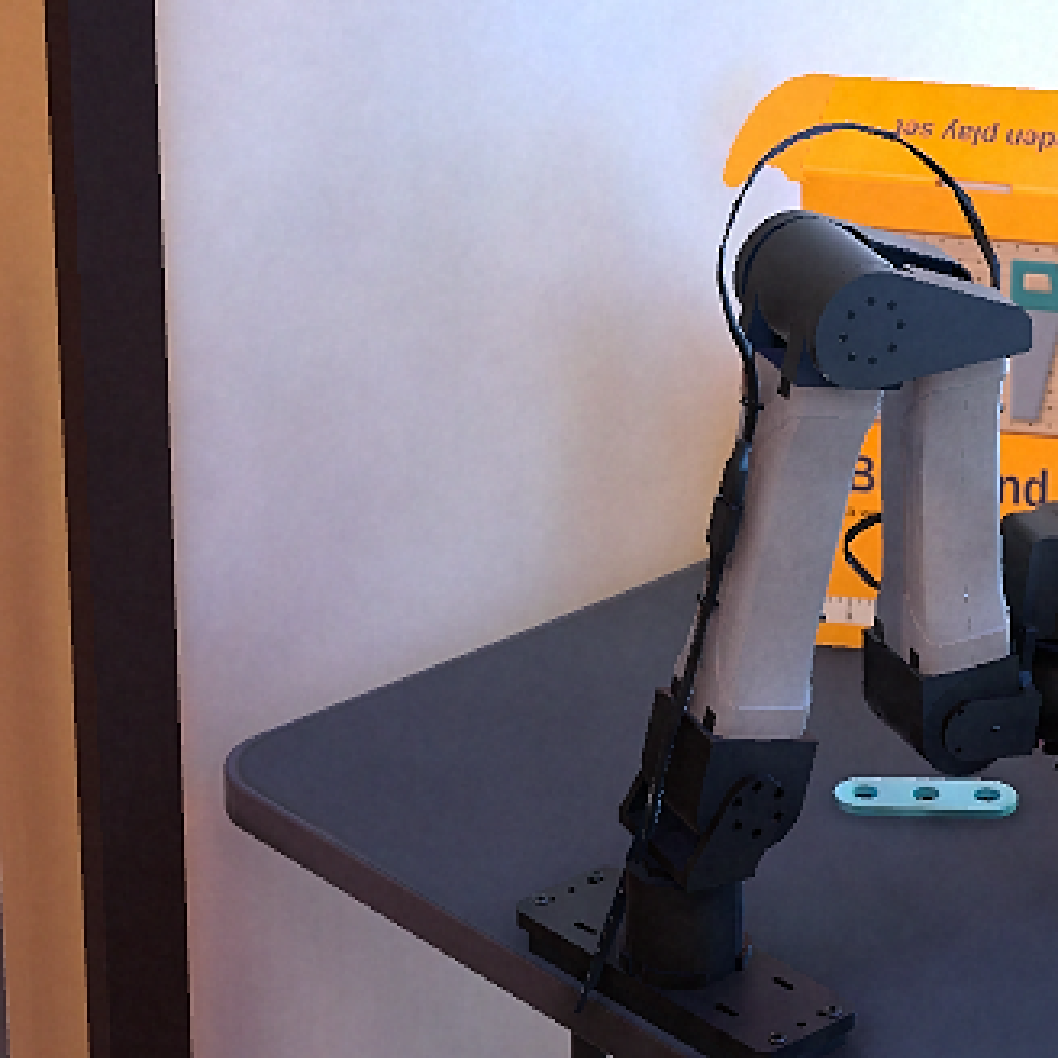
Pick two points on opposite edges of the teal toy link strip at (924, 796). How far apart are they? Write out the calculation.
Actual size ≈ 10.2 cm
Edge pixels: (836, 794), (1015, 800)
Apparent size = √((1015 − 836)² + (800 − 794)²) = 179 px
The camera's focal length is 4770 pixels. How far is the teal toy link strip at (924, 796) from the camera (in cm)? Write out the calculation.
Depth = focal length × actual size / apparent size = 4770 × 10.2 / 179 = 271.8 cm
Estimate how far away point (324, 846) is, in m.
2.651
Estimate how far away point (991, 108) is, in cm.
275.2
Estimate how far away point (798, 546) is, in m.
2.405
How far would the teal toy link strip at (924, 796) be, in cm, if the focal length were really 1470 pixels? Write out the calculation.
Depth = focal length × actual size / apparent size = 1470 × 10.2 / 179 = 83.8 cm
